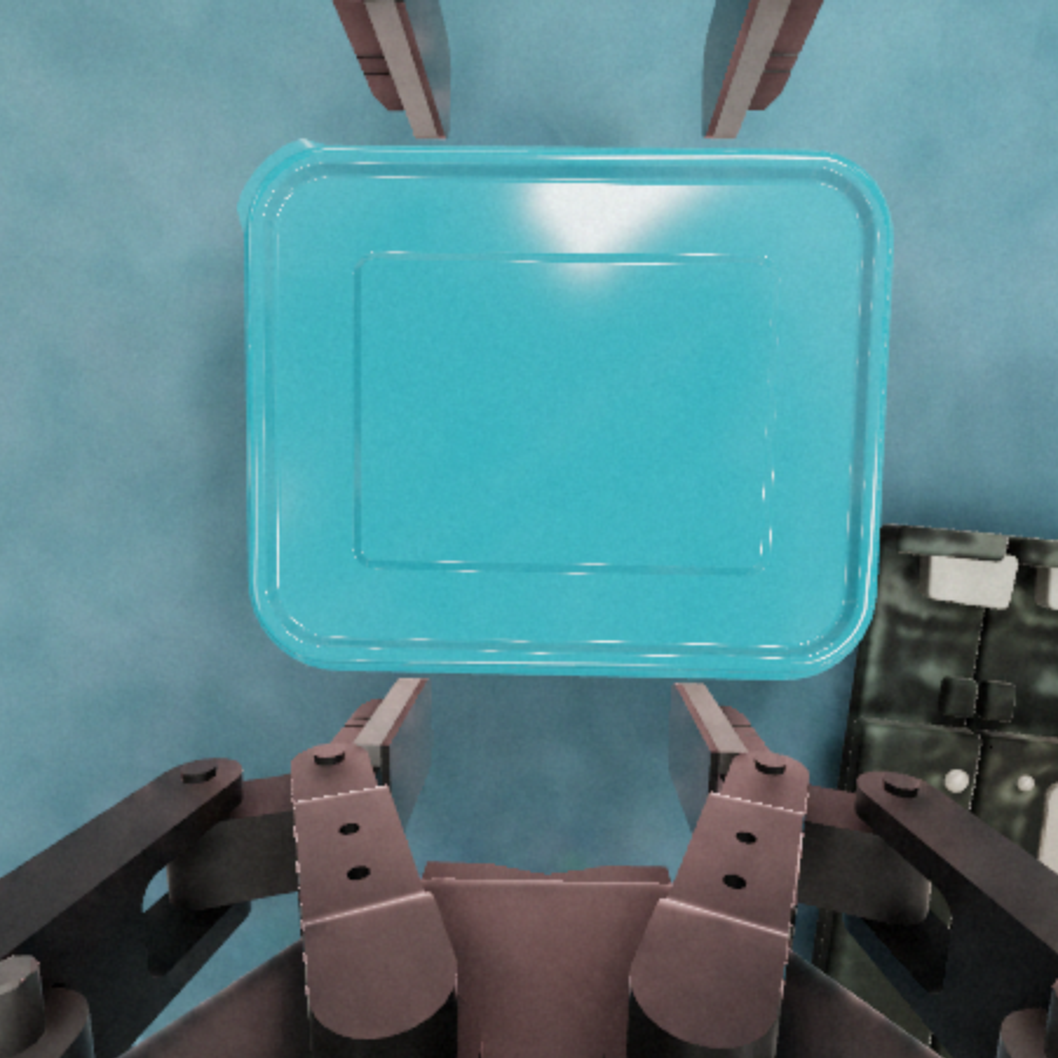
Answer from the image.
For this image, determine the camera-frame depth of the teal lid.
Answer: 143 mm
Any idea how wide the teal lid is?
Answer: 137 mm
